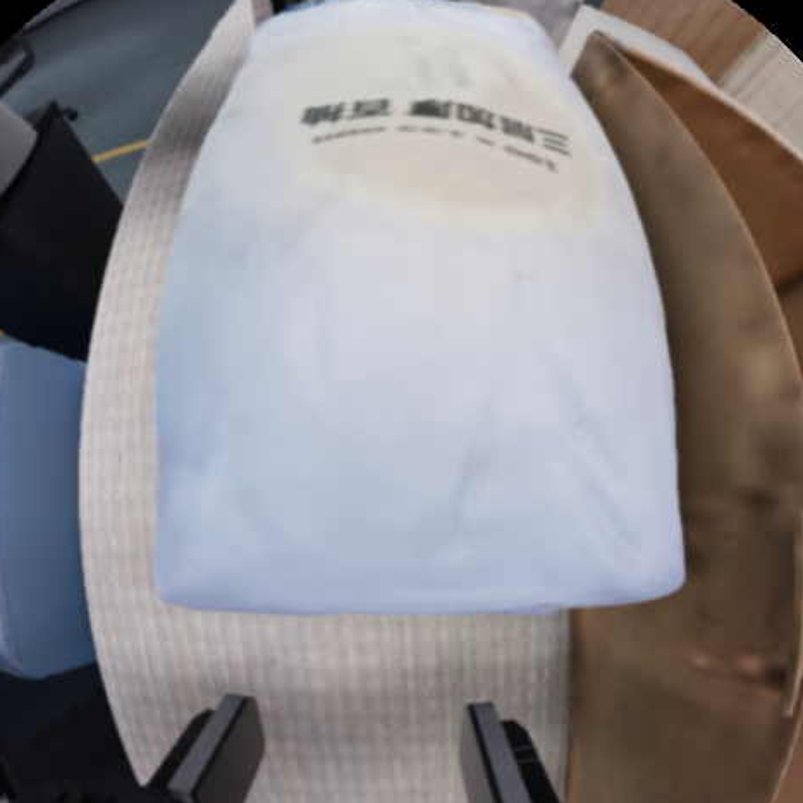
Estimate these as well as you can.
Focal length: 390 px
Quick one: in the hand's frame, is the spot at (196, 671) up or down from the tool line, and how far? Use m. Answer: Move 0.024 metres down.
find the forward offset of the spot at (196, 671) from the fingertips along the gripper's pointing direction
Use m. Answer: 0.053 metres or so.
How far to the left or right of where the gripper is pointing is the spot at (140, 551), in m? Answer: Close to 0.097 metres to the left.
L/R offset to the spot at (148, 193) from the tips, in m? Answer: About 0.129 metres to the left, I think.
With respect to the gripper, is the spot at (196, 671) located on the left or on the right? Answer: From what I can see, left.
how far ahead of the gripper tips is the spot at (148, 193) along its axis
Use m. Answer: I'd say 0.091 metres.
